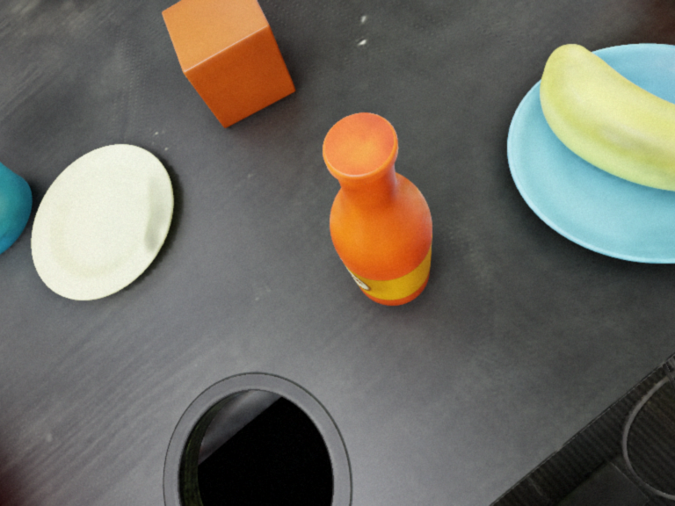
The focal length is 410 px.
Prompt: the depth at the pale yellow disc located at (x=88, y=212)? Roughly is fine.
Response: 9 inches

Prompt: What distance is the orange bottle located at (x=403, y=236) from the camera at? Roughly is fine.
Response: 5 inches

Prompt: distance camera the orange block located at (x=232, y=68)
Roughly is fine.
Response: 8 inches

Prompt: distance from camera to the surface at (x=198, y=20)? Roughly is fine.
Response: 8 inches

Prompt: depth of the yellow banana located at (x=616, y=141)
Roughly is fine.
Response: 6 inches

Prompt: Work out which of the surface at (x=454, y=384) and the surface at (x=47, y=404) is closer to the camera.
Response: the surface at (x=454, y=384)

